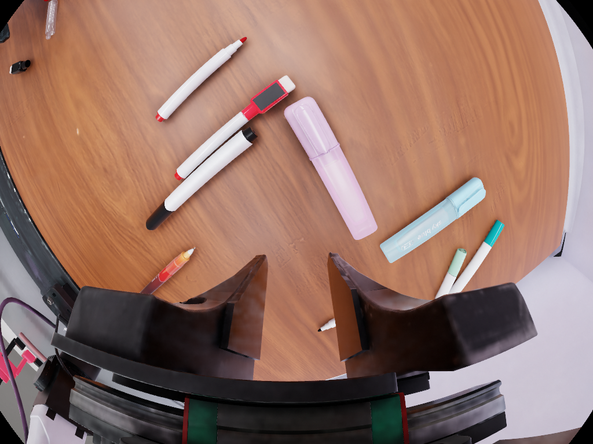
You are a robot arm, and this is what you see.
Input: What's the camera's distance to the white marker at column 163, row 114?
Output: around 147 millimetres
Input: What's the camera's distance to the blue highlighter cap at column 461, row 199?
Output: around 182 millimetres
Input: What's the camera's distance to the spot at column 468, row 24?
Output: around 126 millimetres
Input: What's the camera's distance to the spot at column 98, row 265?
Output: around 210 millimetres
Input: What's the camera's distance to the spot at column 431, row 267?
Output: around 232 millimetres
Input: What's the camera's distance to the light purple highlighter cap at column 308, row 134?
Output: around 152 millimetres
